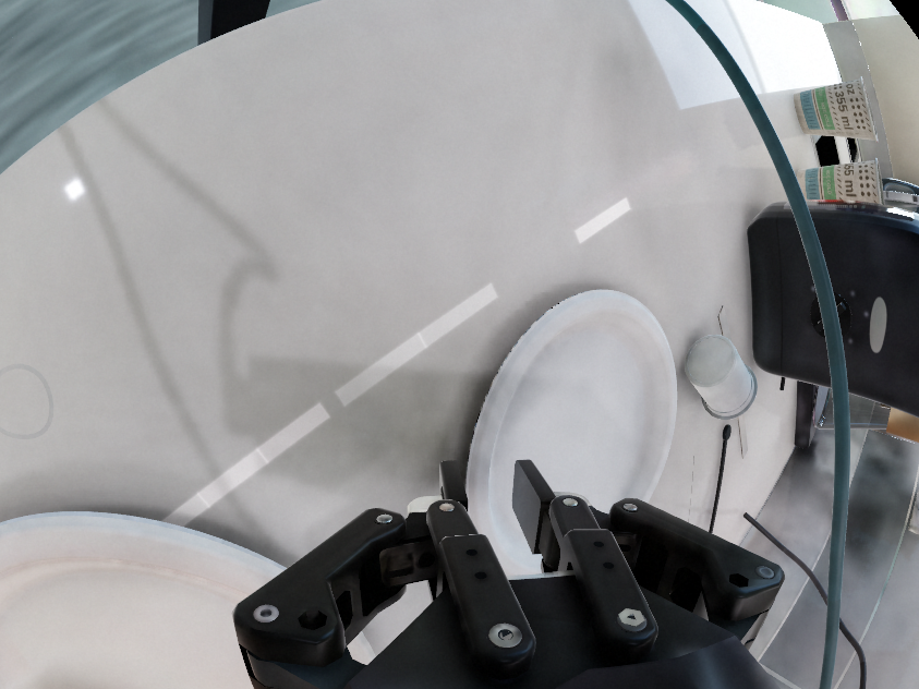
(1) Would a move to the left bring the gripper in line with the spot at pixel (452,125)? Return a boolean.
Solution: True
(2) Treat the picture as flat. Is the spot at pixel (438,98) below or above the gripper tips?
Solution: Above
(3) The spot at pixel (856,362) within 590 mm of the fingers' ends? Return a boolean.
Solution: True
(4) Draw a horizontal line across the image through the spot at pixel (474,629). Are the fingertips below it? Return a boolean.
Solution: False
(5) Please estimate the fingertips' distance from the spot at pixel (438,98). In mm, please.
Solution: 156
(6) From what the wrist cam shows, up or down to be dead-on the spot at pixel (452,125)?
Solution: up
